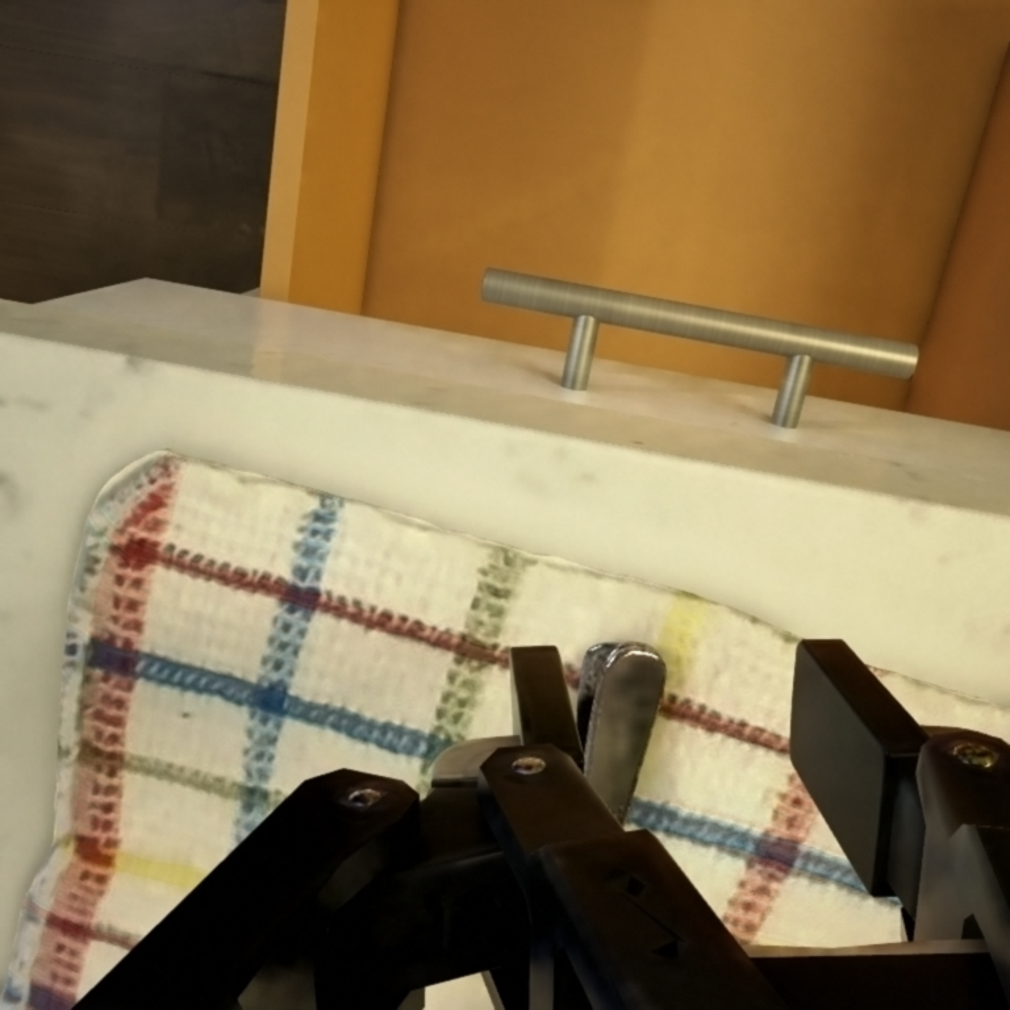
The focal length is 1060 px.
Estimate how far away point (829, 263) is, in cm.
65.5
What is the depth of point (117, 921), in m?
0.29
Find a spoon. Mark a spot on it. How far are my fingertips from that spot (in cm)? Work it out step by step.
Where the fingertips would meet: at (673, 693), depth ≈ 17.0 cm
Spoon: at (642, 680), depth ≈ 24.7 cm
Ahead = object depth − fingertip depth = 24.7 − 17.0 = 7.7 cm
Right of the fingertips ≈ 0.5 cm
Down from the fingertips ≈ 1.1 cm
Distance = √(ahead² + right² + down²) = √(7.7² + 0.5² + 1.1²) = 7.8 cm
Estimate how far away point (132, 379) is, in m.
0.25
